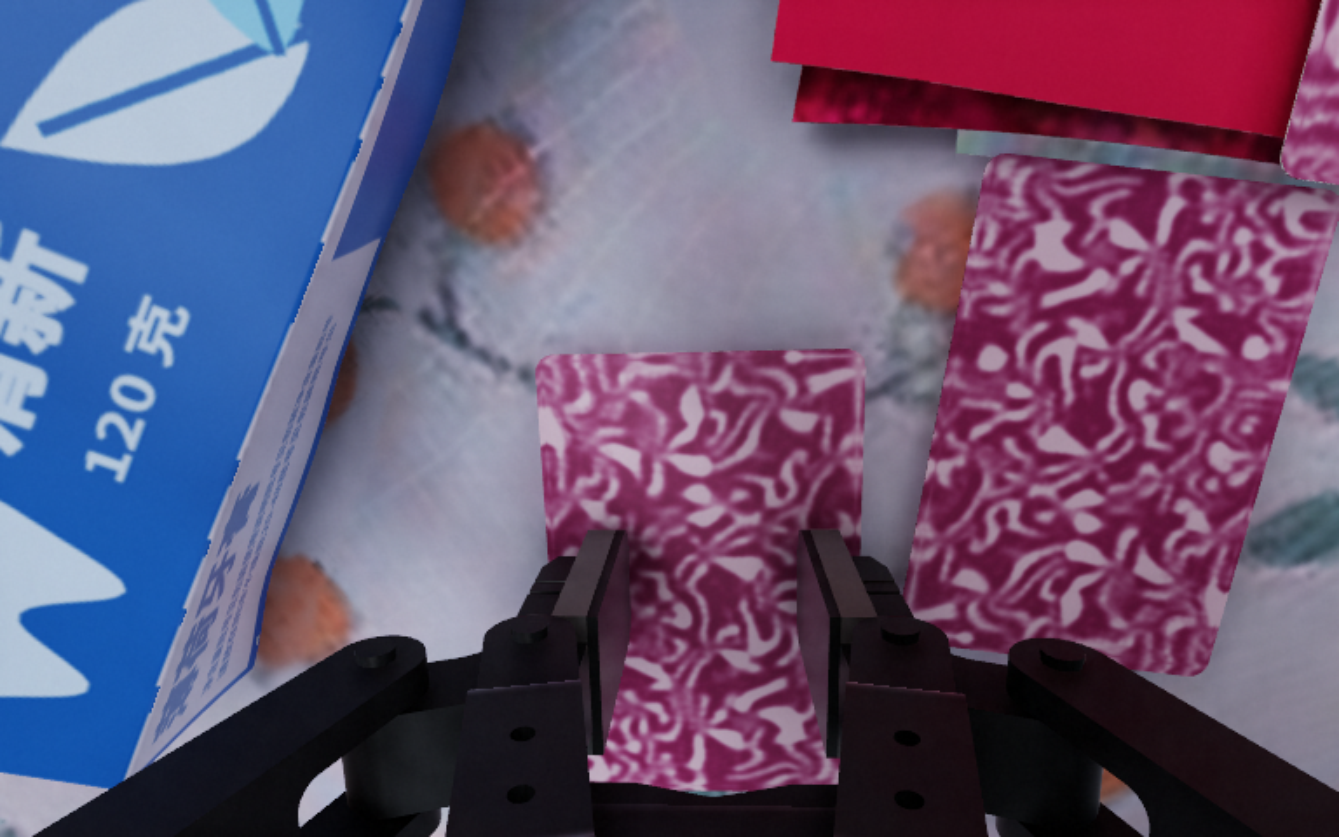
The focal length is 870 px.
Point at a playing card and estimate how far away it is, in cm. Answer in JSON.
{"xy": [1078, 405], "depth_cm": 14.8}
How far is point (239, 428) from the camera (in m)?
0.12
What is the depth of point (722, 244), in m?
0.15
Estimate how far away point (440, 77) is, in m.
0.14
